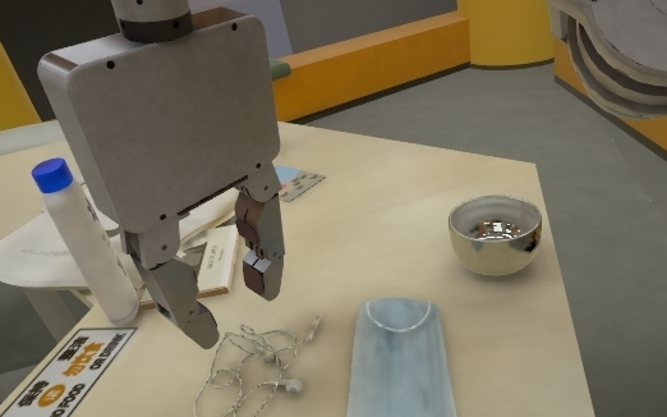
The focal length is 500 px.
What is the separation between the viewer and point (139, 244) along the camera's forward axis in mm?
409

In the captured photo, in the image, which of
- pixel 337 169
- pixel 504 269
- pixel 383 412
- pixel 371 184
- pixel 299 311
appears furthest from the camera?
pixel 337 169

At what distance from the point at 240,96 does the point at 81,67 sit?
0.396ft

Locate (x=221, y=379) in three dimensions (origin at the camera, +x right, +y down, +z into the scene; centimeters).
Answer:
(-11.6, 18.0, 53.4)

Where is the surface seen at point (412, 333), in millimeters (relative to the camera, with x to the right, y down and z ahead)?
(84, 133, 523)

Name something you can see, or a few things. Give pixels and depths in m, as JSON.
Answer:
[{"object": "white printed sticker", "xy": [90, 356], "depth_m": 0.612}, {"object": "silver metal bowl", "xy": [481, 241], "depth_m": 0.551}, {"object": "white bottle", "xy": [68, 201], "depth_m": 0.578}, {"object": "light blue face mask", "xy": [406, 342], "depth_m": 0.513}]

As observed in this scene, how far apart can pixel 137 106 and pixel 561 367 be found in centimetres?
42.0

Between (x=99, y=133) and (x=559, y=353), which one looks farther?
(x=559, y=353)

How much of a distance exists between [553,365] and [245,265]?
1.072ft

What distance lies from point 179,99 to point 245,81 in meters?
0.059

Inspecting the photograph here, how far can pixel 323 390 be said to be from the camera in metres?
0.490

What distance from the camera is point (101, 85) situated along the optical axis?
334 mm

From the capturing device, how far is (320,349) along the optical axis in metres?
0.542

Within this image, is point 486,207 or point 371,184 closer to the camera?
point 486,207

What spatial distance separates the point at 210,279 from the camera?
68.7cm

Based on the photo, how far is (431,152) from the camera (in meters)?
0.948

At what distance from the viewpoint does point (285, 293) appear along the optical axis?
0.645 meters

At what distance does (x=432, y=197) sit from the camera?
0.793m
